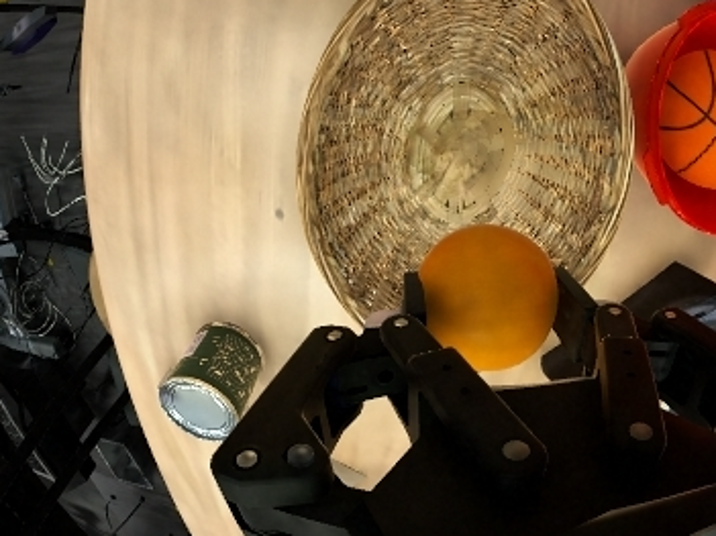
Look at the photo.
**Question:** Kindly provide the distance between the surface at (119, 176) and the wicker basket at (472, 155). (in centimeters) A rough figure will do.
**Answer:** 27 cm.

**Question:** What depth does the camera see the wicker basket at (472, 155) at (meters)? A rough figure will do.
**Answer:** 0.24 m.

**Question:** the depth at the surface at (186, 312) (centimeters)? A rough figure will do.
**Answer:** 34 cm.

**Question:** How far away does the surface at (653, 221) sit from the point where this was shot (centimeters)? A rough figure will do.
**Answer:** 26 cm.

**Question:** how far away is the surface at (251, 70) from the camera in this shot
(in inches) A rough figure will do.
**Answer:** 10 in.

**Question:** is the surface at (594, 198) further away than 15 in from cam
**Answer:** No.

